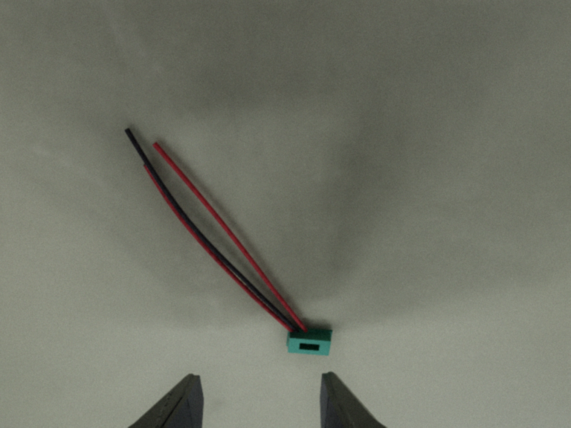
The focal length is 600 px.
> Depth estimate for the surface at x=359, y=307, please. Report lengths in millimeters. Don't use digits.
One hundred sixty millimetres
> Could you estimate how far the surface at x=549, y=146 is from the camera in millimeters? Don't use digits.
One hundred thirty-four millimetres
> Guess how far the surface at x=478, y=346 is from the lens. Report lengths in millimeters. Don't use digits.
One hundred sixty-seven millimetres
